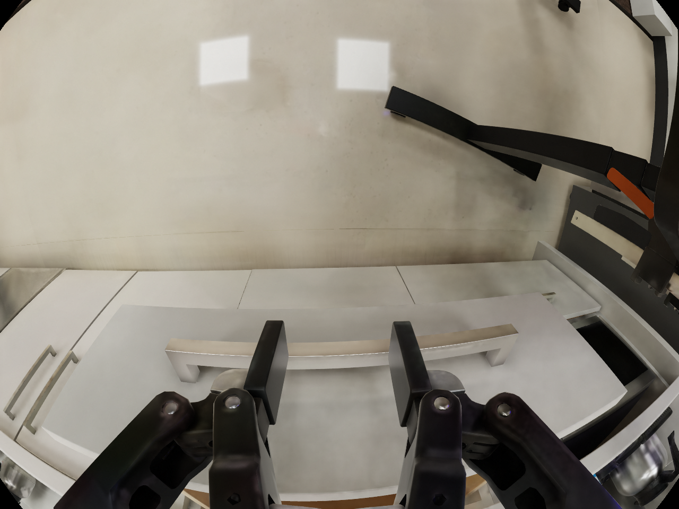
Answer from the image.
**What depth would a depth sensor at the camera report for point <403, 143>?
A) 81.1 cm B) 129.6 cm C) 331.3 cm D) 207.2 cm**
A) 81.1 cm

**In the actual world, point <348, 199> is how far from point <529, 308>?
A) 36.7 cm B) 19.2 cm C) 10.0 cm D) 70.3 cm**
D) 70.3 cm

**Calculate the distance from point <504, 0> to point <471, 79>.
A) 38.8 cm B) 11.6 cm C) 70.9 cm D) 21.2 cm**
A) 38.8 cm

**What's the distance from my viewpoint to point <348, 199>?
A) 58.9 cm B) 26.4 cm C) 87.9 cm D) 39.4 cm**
C) 87.9 cm

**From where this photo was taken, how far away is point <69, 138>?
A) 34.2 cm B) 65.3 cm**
B) 65.3 cm

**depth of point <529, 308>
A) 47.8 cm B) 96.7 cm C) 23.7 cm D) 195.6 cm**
C) 23.7 cm

